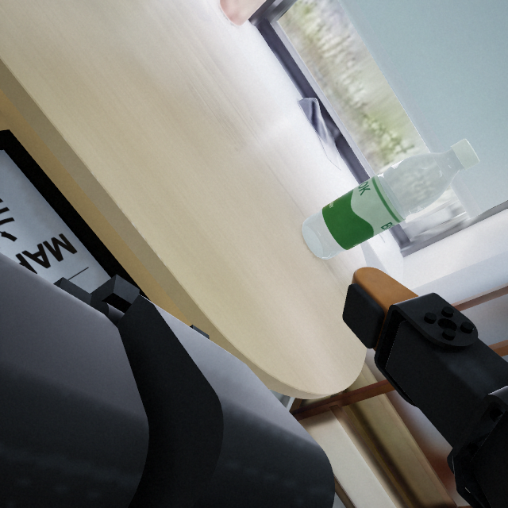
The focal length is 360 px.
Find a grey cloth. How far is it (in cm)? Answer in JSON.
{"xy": [310, 108], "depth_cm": 110.0}
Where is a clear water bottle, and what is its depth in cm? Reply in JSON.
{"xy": [377, 199], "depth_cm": 39.8}
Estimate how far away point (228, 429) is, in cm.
3.3
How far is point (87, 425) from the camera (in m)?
0.03
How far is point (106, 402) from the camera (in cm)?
3.0
